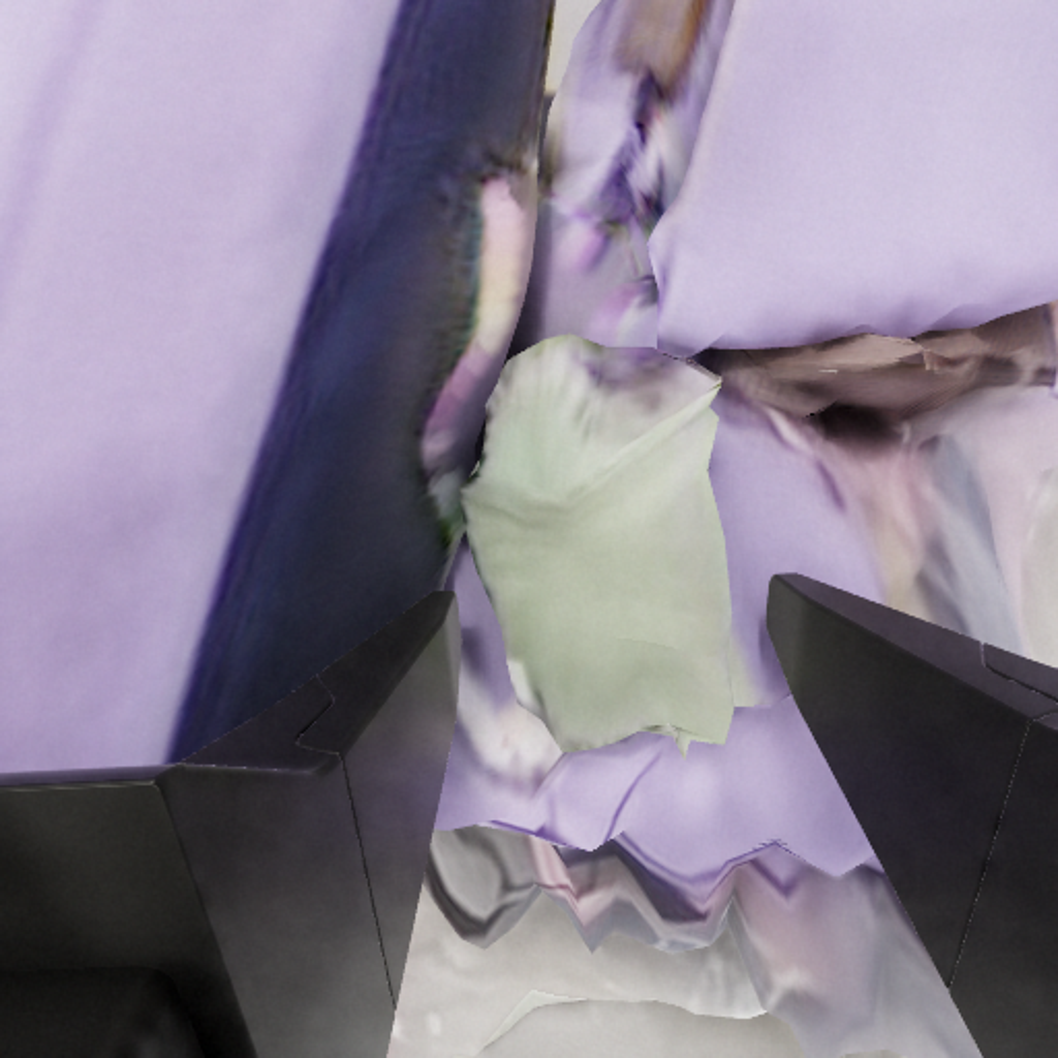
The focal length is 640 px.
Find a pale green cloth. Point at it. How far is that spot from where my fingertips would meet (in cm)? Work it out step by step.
Where the fingertips would meet: pixel (612, 611), depth ≈ 11.1 cm
Pale green cloth: pixel (616, 598), depth ≈ 10.9 cm
Forward = object depth − fingertip depth = 10.9 − 11.1 = -0.2 cm
Right of the fingertips ≈ 0.0 cm
Down from the fingertips ≈ -0.3 cm
Distance = √(forward² + right² + down²) = √((-0.2)² + 0.0² + (-0.3)²) = 0.4 cm
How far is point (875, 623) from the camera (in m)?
0.083
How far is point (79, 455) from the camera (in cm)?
7.4
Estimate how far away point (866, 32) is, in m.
0.129
